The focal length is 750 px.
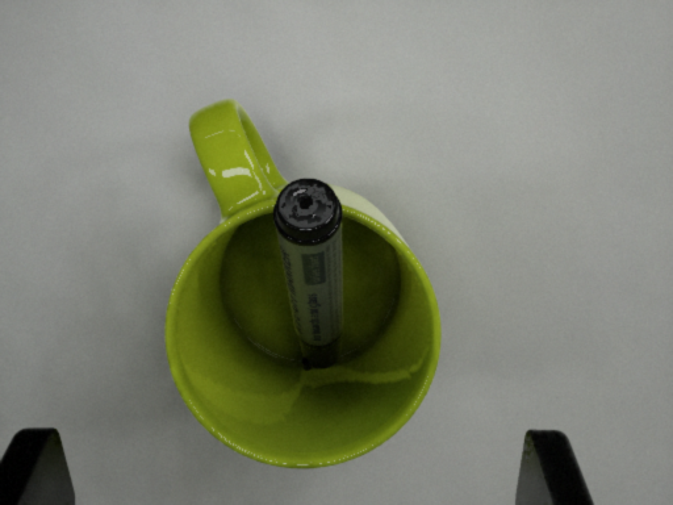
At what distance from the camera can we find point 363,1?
30.3 centimetres

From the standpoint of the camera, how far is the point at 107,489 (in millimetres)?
337

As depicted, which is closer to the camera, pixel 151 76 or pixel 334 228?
pixel 334 228

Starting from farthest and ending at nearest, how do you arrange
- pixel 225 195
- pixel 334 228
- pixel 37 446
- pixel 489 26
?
pixel 489 26 → pixel 225 195 → pixel 334 228 → pixel 37 446

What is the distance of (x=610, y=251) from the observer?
32.0cm

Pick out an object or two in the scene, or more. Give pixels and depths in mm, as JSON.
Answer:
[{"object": "marker", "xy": [314, 207], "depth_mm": 200}]

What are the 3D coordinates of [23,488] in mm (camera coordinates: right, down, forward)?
(-51, 38, 122)

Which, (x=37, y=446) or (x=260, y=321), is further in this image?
(x=260, y=321)

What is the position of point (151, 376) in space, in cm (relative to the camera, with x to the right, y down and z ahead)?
(-8.1, 5.4, 32.9)

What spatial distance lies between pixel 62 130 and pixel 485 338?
200 mm

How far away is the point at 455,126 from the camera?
31.1 cm

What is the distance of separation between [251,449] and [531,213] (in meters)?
0.158

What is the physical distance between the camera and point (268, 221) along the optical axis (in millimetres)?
310

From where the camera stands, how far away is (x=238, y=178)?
0.233 metres

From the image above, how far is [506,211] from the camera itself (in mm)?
317

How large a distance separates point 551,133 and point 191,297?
0.540ft

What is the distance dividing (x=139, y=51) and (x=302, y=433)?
0.549 ft

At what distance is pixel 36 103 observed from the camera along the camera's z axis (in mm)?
310
